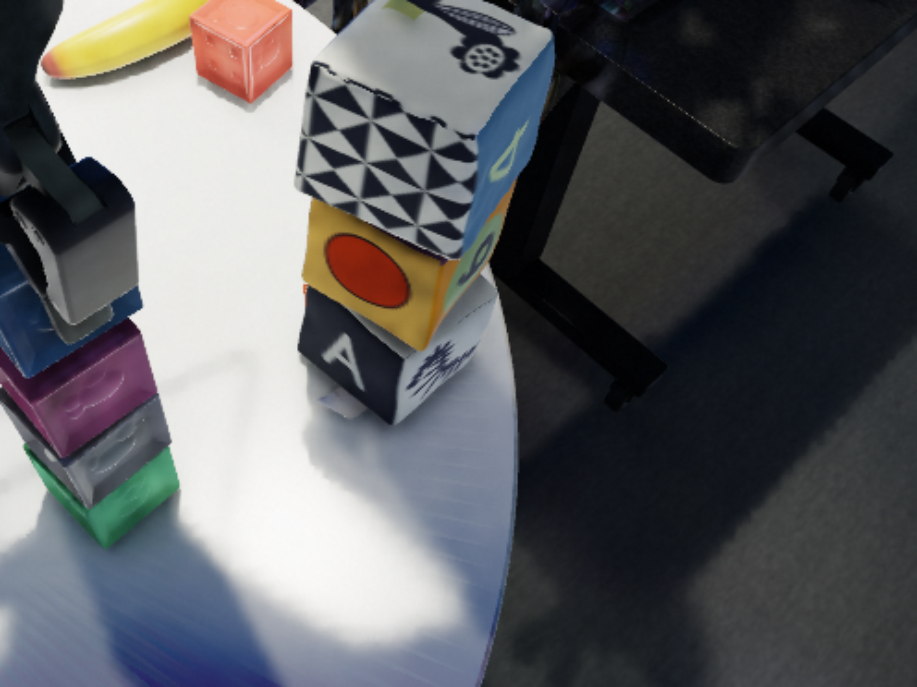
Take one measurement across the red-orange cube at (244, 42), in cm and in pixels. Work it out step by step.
Real span: about 8.7 cm
Opposite edges: (192, 13), (291, 68)
Span in pixels = sqrt((291 - 192)^2 + (68 - 13)^2) = 113 px
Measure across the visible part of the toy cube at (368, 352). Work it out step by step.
Real span: about 10.6 cm
Opposite edges: (303, 356), (476, 347)
Span in pixels = sqrt((476 - 303)^2 + (356 - 347)^2) = 173 px
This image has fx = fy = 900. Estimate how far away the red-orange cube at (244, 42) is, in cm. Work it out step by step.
Distance = focal length * real span / span in pixels = 900 * 8.7 / 113 = 69.3 cm
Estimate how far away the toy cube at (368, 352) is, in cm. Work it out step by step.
Distance = focal length * real span / span in pixels = 900 * 10.6 / 173 = 55.1 cm
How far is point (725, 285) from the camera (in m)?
1.56
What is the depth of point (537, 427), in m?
1.39
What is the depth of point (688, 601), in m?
1.27
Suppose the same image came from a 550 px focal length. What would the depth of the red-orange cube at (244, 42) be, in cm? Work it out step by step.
Distance = focal length * real span / span in pixels = 550 * 8.7 / 113 = 42.3 cm
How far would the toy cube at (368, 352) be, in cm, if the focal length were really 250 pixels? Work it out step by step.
Distance = focal length * real span / span in pixels = 250 * 10.6 / 173 = 15.3 cm
